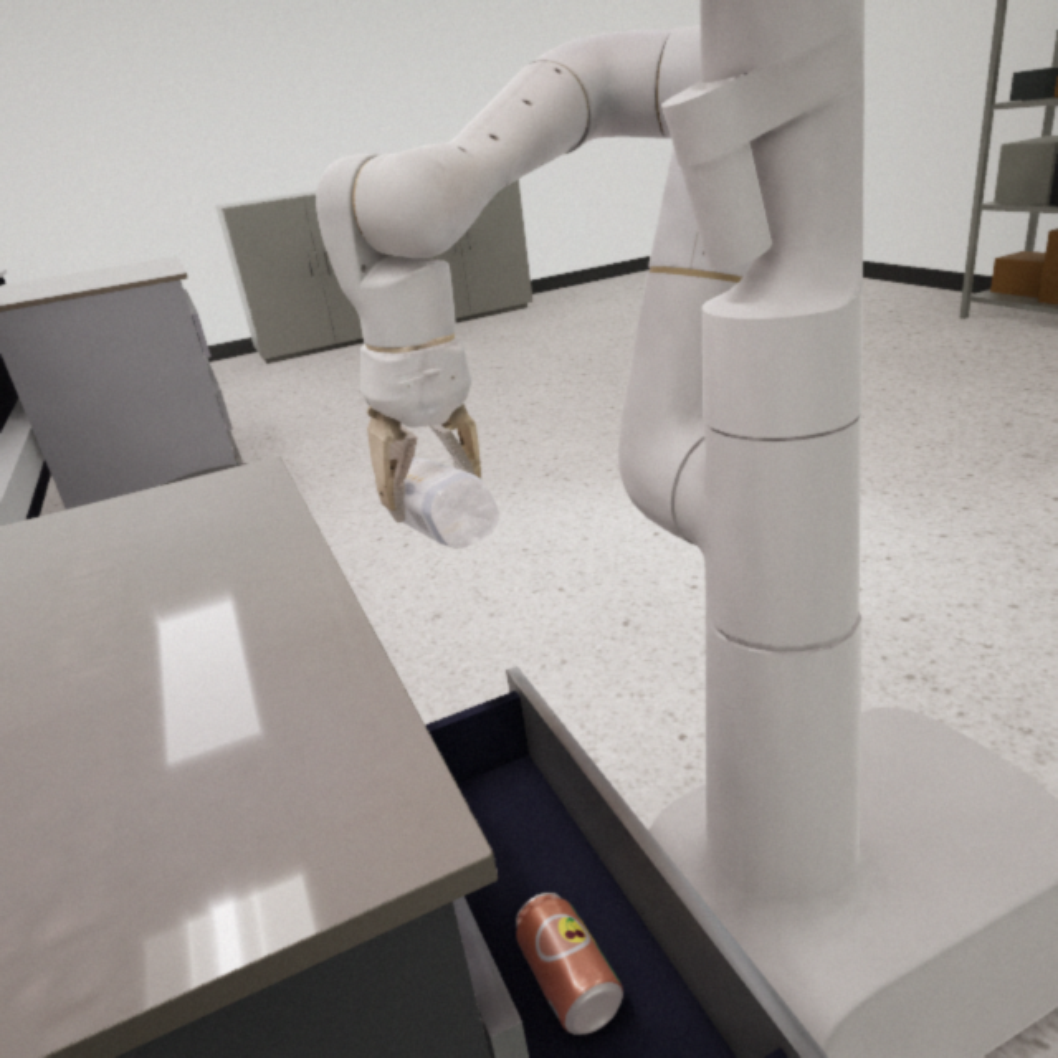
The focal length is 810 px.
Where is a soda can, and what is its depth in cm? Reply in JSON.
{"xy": [554, 931], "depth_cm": 79.2}
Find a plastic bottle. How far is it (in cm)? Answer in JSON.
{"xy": [452, 498], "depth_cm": 68.9}
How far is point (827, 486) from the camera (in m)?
0.714
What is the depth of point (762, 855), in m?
0.897
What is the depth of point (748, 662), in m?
0.803
